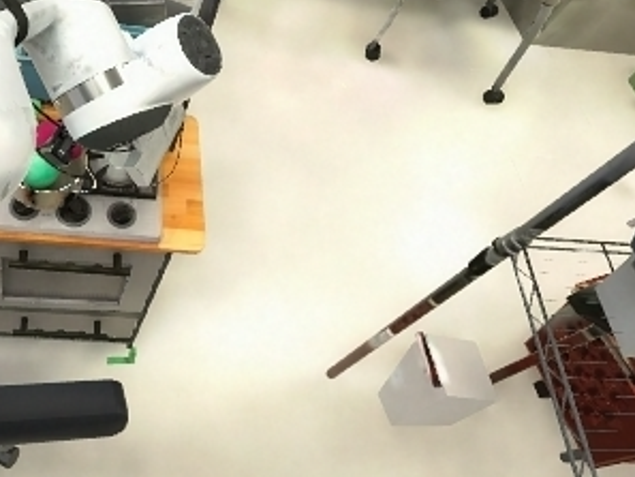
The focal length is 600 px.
The distance between the camera and the spot at pixel (462,467) comes out to one hundred sixty-seven centimetres.
Of the spot at pixel (131,118) and the spot at pixel (163,463), the camera is farther from the spot at pixel (163,463).
Between the spot at pixel (375,416) and the spot at pixel (373,3), the one closer to the camera is the spot at pixel (375,416).
The distance between the lens and the spot at pixel (302,424) is one hundred fifty-four centimetres.
The camera sees the spot at pixel (231,401) at a depth of one hundred forty-nine centimetres.
The distance separating the spot at pixel (462,467) and the spot at pixel (375,416) is roughly twenty-two centimetres.
As the crow flies, the spot at pixel (373,3) to the spot at pixel (131,118) is two hundred fifteen centimetres.
